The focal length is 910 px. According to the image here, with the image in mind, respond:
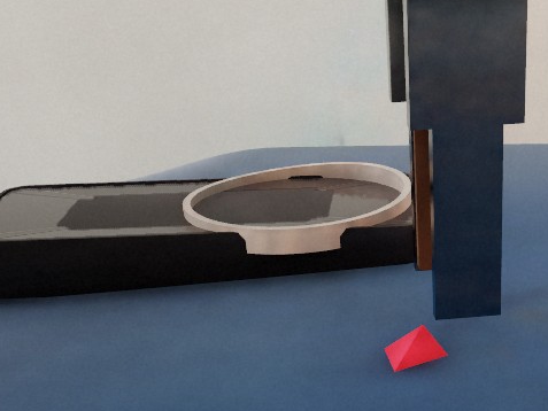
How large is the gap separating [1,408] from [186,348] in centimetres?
5.1

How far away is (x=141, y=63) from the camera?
2.791 feet

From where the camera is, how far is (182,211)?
1.115 feet

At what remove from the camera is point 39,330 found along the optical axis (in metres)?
0.29

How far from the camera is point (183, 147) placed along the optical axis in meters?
0.86

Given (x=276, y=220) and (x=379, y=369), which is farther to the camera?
(x=276, y=220)

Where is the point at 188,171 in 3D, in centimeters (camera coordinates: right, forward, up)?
(-4.2, 46.7, 1.7)

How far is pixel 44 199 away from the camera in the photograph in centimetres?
36.8

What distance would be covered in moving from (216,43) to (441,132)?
639 millimetres

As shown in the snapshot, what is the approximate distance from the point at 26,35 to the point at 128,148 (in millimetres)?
134

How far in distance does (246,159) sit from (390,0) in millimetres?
247

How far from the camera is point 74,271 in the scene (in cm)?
31.2

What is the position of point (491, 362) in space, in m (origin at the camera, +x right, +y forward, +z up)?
(0.056, 0.231, -0.041)

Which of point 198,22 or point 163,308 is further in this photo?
point 198,22

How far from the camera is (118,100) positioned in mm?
868

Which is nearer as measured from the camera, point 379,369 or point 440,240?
point 440,240

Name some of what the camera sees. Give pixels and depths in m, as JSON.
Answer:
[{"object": "beige-white ring", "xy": [323, 238], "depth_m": 0.301}, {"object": "black smartphone", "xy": [22, 223], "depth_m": 0.337}]

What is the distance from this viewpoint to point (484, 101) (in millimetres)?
200
